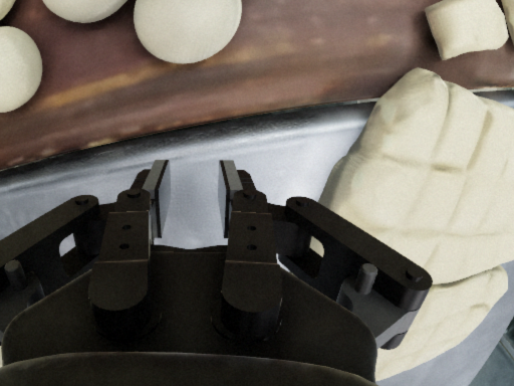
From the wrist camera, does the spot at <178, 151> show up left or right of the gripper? left
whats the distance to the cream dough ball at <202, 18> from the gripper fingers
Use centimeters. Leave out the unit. 8.7
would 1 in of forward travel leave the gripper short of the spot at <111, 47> Yes
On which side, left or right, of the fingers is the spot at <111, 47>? left
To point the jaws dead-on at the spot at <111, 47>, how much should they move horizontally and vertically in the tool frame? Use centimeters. 5.4 left; 6.6 up
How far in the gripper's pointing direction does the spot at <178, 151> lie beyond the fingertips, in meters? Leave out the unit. 0.069
